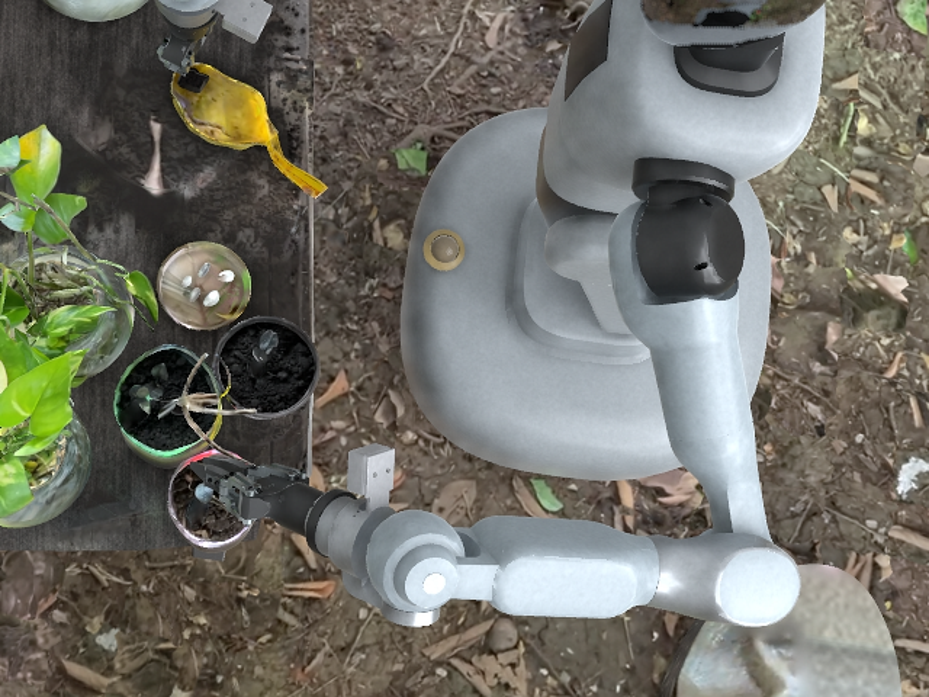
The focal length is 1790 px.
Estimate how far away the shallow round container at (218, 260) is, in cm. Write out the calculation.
Real size ≈ 11.4 cm
Edge pixels: (156, 286), (251, 286)
Size in the image = 251 - 156 = 95 px
Depth = focal length * real size / size in the image = 1790 * 11.4 / 95 = 214.8 cm
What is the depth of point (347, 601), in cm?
283.2
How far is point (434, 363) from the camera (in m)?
2.658
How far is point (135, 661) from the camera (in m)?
2.765
